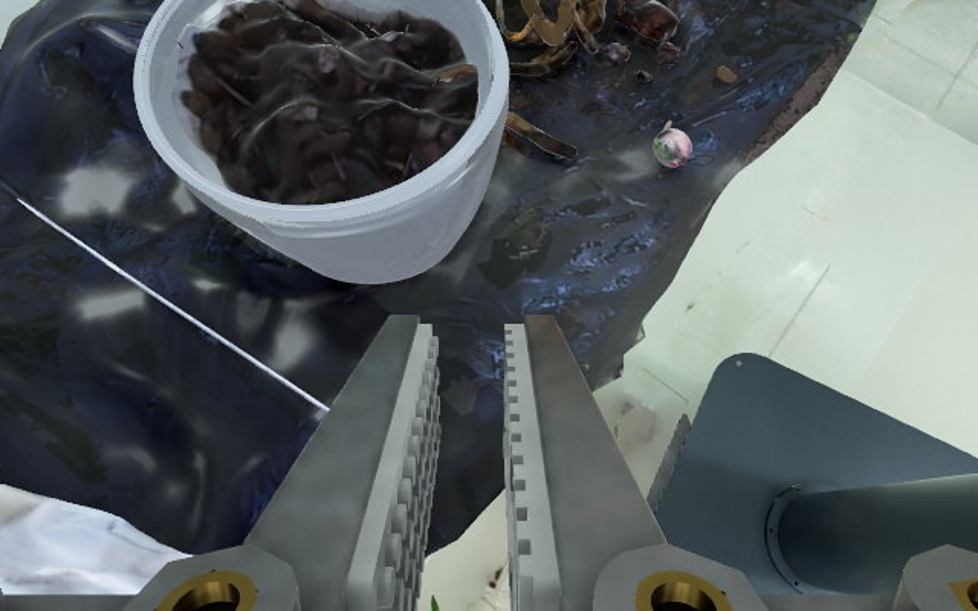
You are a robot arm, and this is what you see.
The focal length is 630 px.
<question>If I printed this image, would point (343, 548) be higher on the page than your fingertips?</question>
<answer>no</answer>
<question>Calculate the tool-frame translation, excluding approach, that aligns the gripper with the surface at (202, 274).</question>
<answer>left by 14.0 centimeters, then down by 4.8 centimeters</answer>
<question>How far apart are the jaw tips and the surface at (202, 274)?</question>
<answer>25.7 centimeters</answer>
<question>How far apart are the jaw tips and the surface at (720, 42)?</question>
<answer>36.6 centimeters</answer>
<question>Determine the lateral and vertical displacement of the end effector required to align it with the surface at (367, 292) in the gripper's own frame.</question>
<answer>left by 6.0 centimeters, then down by 6.0 centimeters</answer>
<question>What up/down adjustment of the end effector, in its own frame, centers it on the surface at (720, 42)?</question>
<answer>up by 6.4 centimeters</answer>
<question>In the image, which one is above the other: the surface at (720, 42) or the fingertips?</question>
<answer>the surface at (720, 42)</answer>
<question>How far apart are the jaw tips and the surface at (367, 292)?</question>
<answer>23.5 centimeters</answer>
